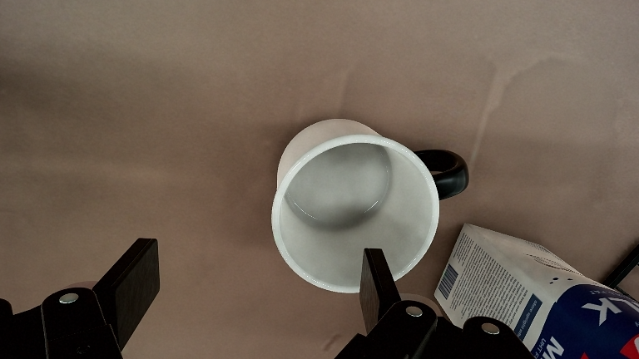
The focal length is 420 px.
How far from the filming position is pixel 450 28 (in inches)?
11.74

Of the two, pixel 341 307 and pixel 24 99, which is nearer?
pixel 24 99

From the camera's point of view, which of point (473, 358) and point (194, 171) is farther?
point (194, 171)

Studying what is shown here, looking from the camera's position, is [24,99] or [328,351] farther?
[328,351]

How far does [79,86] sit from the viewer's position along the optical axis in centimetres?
28.4

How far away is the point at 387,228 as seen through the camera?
0.291 metres

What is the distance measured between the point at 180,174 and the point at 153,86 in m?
0.064

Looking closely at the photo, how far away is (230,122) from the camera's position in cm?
30.1

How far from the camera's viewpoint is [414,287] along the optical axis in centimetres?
35.6

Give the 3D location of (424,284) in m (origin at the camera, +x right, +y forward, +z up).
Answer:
(0.089, 0.356, -0.089)

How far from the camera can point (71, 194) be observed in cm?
30.4

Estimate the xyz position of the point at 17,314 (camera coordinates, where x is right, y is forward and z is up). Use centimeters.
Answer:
(-8.0, 11.2, -3.6)

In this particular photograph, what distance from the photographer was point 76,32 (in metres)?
0.274

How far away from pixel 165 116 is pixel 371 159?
15.1cm

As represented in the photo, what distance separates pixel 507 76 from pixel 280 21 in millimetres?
171

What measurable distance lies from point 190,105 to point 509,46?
23.3 centimetres

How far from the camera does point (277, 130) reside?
0.306 metres

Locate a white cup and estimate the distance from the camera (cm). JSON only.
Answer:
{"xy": [375, 204], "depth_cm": 32.3}
